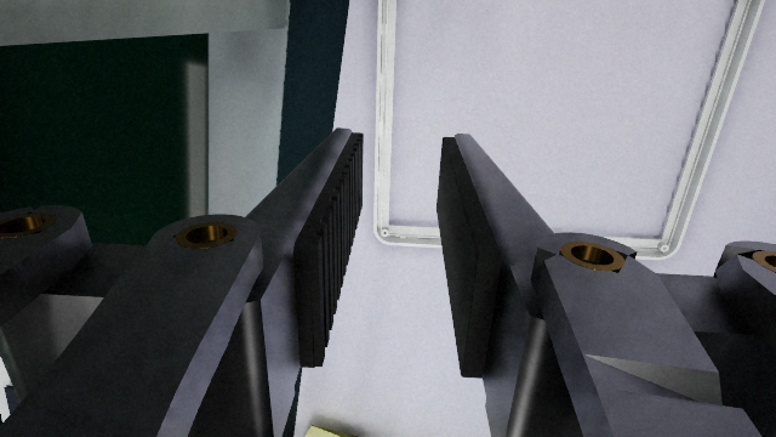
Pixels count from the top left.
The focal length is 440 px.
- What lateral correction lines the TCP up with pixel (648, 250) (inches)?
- Right by 5.5 inches.
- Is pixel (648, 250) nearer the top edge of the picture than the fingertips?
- No.
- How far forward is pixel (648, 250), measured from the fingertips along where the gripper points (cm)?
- Approximately 12.0 centimeters.
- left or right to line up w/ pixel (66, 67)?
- Left.
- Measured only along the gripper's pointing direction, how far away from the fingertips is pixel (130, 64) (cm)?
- Approximately 13.8 centimeters.
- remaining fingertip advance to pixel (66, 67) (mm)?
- Approximately 138 millimeters.
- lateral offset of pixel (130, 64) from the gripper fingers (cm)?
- Left by 15.0 centimeters.
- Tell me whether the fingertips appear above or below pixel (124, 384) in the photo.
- Above.
